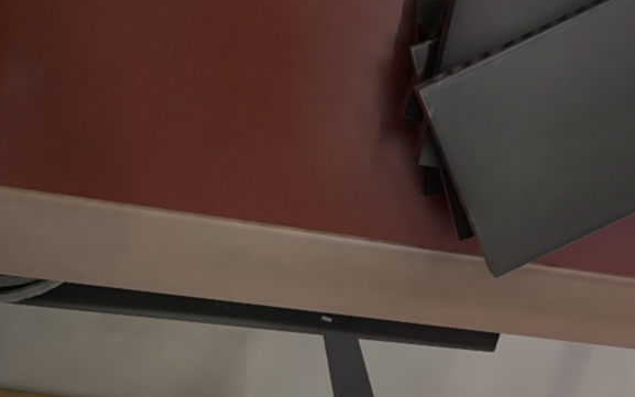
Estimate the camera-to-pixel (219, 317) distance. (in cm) roughly 40.4 centimeters
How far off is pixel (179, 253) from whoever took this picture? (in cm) roughly 28.9 centimeters
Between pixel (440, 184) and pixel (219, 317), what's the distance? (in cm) roughly 18.8 centimeters
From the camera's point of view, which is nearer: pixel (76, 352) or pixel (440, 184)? pixel (440, 184)
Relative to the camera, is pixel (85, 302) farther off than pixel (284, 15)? yes
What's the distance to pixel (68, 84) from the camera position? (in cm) roughly 26.4 centimeters
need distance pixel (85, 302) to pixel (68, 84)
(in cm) roughly 17.3 centimeters
